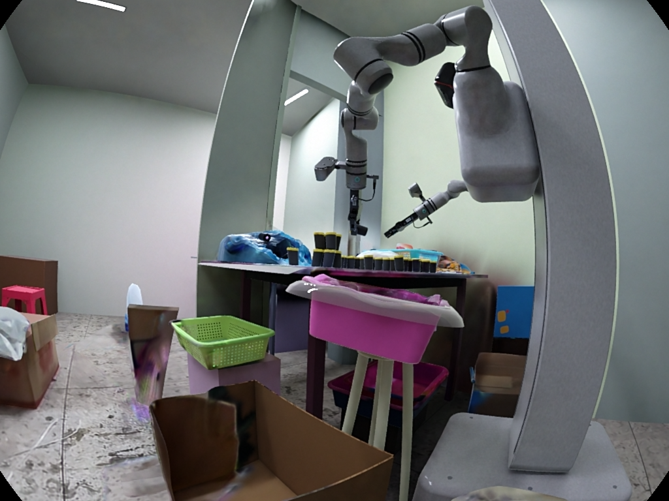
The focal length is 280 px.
am i right that the green basket at (202, 349) is further from camera than the stool at (362, 357)
Answer: Yep.
Find the real distance, not the image one, between the green basket at (202, 349) and the stool at (362, 357). Give it in centimetres. Reply in plain English.
Answer: The distance is about 47.3 cm.
Camera-to-spot at pixel (204, 267) range? Give it in centimetres. Reply in plain English.
Answer: About 116.5 cm.
Which object, the spot at pixel (166, 356) or the spot at pixel (121, 440), has more distance to the camera? Reply in plain English.
Answer: The spot at pixel (166, 356) is the farther one.
What's the range from the camera to the spot at pixel (202, 443)? Give it in centimetres. Reply in plain English.
Answer: Somewhere near 62.8 cm.
Can you tell how far the spot at pixel (223, 258) is from the camera? Give it in centimetres. Reply in plain English.
Answer: Its depth is about 90.7 cm.
